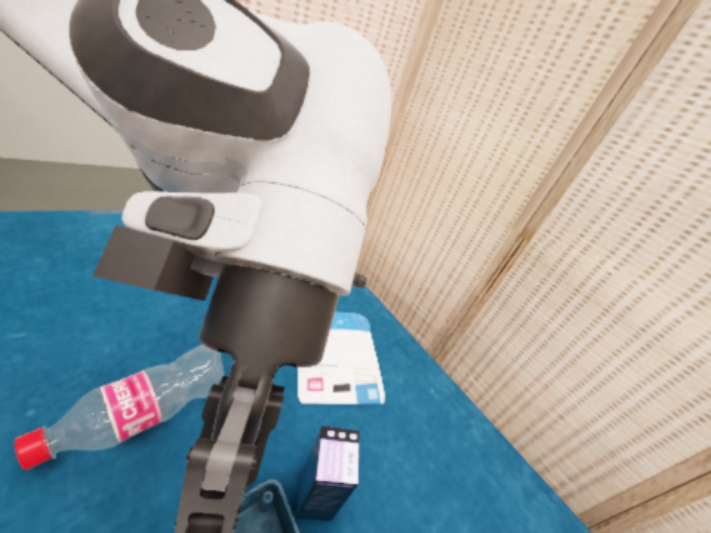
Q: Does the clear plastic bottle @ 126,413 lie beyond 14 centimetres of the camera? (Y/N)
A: Y.
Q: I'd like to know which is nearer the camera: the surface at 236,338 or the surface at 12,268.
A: The surface at 236,338.
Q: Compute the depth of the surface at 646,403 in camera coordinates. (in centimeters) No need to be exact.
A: 49 centimetres.
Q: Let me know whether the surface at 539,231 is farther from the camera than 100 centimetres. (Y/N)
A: N.
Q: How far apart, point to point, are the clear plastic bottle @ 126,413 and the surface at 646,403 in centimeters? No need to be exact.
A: 76 centimetres.
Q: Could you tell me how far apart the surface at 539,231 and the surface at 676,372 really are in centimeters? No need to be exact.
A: 32 centimetres.
